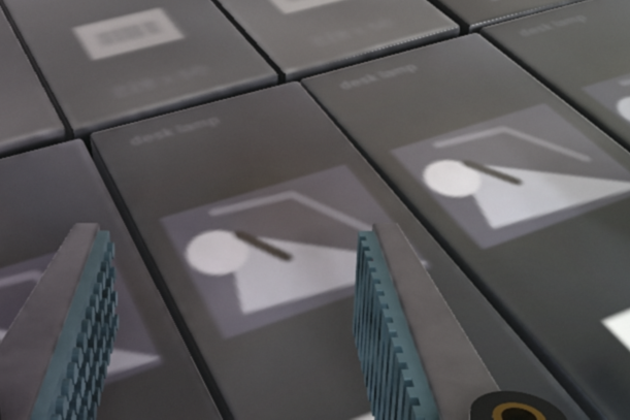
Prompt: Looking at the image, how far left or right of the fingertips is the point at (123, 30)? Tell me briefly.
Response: Around 42 mm left.

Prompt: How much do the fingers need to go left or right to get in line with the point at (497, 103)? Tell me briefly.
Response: Roughly 85 mm right.

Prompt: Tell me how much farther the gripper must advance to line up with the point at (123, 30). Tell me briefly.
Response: 168 mm along the approach axis.

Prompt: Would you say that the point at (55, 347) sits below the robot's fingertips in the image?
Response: Yes.

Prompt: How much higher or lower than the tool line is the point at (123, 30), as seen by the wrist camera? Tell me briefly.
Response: Moving 16 mm up aligns it.

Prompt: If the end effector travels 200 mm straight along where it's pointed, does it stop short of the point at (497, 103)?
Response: no

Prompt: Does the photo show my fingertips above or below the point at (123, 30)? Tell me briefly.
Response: In the photo, the fingertips are below the point at (123, 30).

